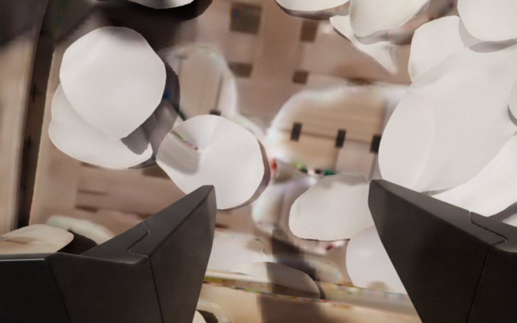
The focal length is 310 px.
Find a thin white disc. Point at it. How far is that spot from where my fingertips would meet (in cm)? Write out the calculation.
Where the fingertips would meet: at (291, 196), depth: about 11.1 cm
Thin white disc: at (118, 77), depth: about 13.1 cm
Ahead = object depth - fingertip depth = 13.1 - 11.1 = 2.0 cm
Right of the fingertips: about -7.2 cm
Down from the fingertips: about -4.9 cm
Distance = sqrt(ahead^2 + right^2 + down^2) = sqrt(2.0^2 + (-7.2)^2 + (-4.9)^2) = 8.9 cm
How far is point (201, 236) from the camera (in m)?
0.089
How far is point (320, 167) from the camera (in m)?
0.145
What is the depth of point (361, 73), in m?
0.140
